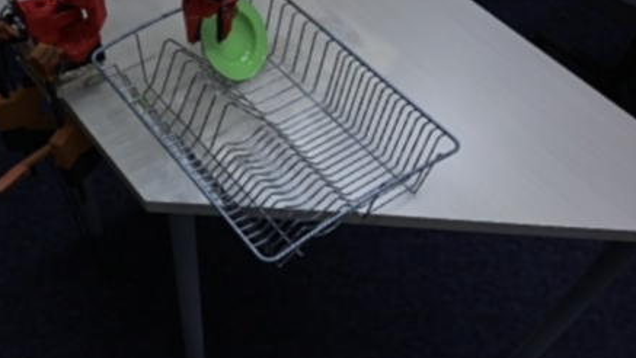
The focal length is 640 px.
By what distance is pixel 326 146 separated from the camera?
933 millimetres

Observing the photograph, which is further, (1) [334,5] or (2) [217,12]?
(1) [334,5]

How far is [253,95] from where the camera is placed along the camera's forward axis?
0.98m

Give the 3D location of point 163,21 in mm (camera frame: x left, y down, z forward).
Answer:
(259, -264, 1072)

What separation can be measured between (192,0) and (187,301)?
1.821 feet

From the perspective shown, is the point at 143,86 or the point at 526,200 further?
the point at 143,86

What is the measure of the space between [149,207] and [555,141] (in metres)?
0.59

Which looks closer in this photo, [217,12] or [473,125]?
[217,12]

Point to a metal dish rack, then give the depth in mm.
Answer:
(348, 204), 834 mm

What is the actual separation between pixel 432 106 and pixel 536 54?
0.745 ft

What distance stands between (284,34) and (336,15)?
105 millimetres

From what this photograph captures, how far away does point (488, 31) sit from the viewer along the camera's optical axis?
1137mm

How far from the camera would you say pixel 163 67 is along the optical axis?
39.41 inches

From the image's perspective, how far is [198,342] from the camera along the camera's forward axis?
129.6 centimetres

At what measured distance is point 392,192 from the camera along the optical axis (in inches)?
35.10

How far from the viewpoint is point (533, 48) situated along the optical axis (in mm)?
1118

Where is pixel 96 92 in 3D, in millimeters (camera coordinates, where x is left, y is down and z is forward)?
(334, -132, 952)

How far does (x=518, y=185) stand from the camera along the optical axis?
92.5 cm
